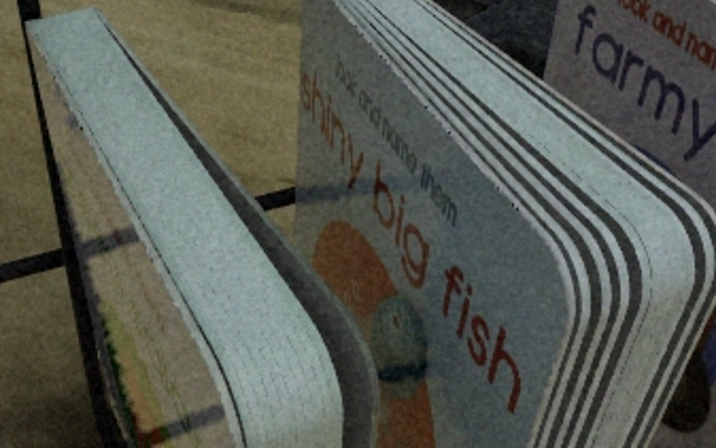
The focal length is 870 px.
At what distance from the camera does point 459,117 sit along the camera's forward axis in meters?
0.125

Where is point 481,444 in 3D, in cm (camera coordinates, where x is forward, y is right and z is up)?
(12.9, 1.7, -3.2)

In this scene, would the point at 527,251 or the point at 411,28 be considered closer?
the point at 527,251

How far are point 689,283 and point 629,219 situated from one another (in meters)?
0.010

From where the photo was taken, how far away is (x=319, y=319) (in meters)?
0.097

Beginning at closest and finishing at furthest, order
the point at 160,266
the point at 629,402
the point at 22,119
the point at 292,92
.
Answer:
the point at 160,266 → the point at 629,402 → the point at 22,119 → the point at 292,92

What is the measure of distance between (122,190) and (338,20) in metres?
0.059

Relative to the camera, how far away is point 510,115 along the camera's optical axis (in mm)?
124

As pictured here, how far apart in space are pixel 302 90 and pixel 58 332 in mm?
102

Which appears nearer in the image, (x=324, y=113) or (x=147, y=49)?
(x=324, y=113)

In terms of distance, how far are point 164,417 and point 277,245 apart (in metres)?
0.039

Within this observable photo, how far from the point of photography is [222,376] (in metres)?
0.084

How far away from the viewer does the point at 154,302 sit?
103 mm

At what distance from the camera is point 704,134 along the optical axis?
0.553ft

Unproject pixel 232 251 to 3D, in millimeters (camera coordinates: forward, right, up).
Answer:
(98, -14, -3)

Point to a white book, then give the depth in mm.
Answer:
(232,446), 85 mm

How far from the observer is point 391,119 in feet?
0.448

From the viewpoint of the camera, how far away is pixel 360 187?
6.09 inches
